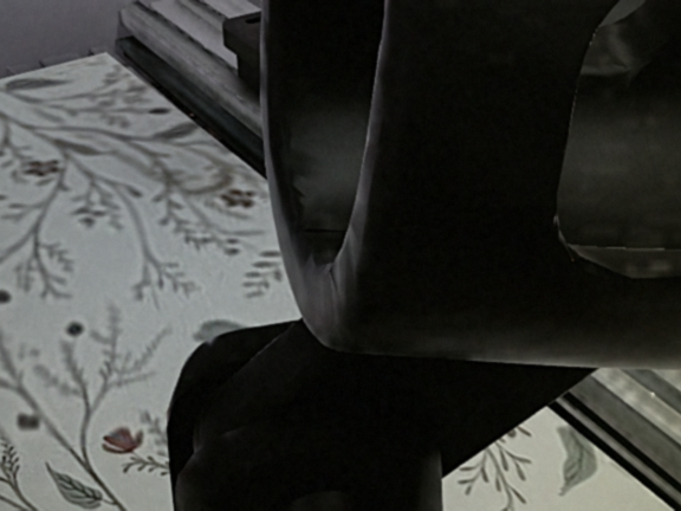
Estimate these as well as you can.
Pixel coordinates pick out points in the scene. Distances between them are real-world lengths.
[request] Give me the direct distance from point (116, 127) to point (611, 168).
[reply] Around 430 millimeters
[request] Camera-to-point (116, 127) range?
[reply] Around 498 millimeters
[request] How far off is point (73, 272) from whoever took this picture?
[reply] Around 397 millimeters
[request] Depth of point (23, 2) from the viewer?
[reply] Around 594 millimeters
[request] How far away does point (611, 168) sit from the point where this was shot?
[reply] Around 91 millimeters
